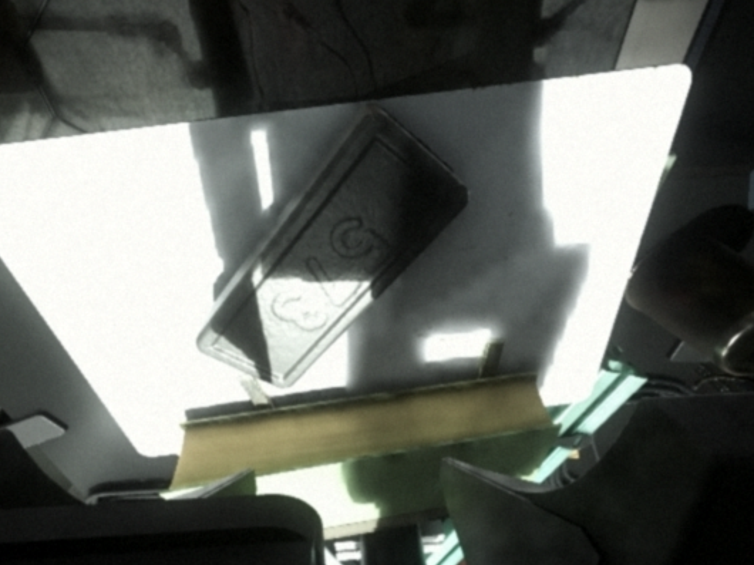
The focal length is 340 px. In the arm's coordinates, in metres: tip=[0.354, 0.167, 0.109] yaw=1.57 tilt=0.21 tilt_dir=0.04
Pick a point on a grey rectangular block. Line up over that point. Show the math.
Grey rectangular block: at (289, 309)
Going straight down, the gripper lands at: (346, 351)
Error right in the picture ≈ -0.023 m
Error up in the picture ≈ 0.054 m
Picture right, in the arm's axes = (cos(yaw), sin(yaw)) = (cos(1.57), sin(1.57)) = (0.001, 1.000)
Picture up, in the arm's axes = (-sin(yaw), cos(yaw)) = (-1.000, 0.001)
Move = error right · picture right + error up · picture up = -0.023 · (0.001, 1.000) + 0.054 · (-1.000, 0.001) = (-0.054, -0.023) m
Target = tip + move = (0.354, 0.167) + (-0.054, -0.023) = (0.300, 0.144) m
Distance to move = √((-0.054)² + (-0.023)²) = 0.059 m
Lined up to begin with (within 0.02 m)? 0.059 ≥ 0.02, so no
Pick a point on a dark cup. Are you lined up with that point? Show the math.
Dark cup: at (716, 316)
Going straight down, the gripper lands at: (346, 351)
Error right in the picture ≈ 0.214 m
Error up in the picture ≈ 0.016 m
Picture right, in the arm's axes = (cos(yaw), sin(yaw)) = (cos(1.57), sin(1.57)) = (0.001, 1.000)
Picture up, in the arm's axes = (-sin(yaw), cos(yaw)) = (-1.000, 0.001)
Move = error right · picture right + error up · picture up = 0.214 · (0.001, 1.000) + 0.016 · (-1.000, 0.001) = (-0.016, 0.214) m
Target = tip + move = (0.354, 0.167) + (-0.016, 0.214) = (0.338, 0.381) m
Distance to move = √((-0.016)² + 0.214²) = 0.215 m
Lined up (within 0.02 m)? 0.215 ≥ 0.02, so no
